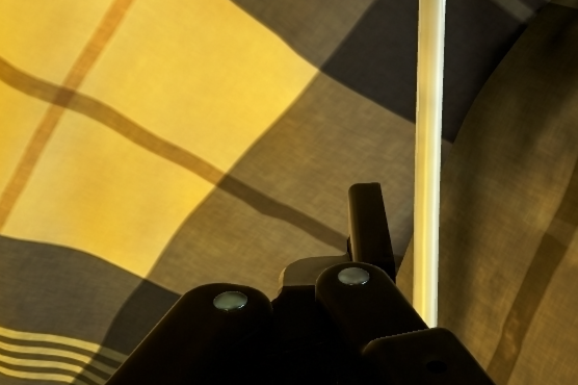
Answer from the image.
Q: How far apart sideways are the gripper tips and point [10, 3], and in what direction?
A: Left by 5.8 inches.
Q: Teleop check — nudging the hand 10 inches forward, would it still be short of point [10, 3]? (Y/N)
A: N.
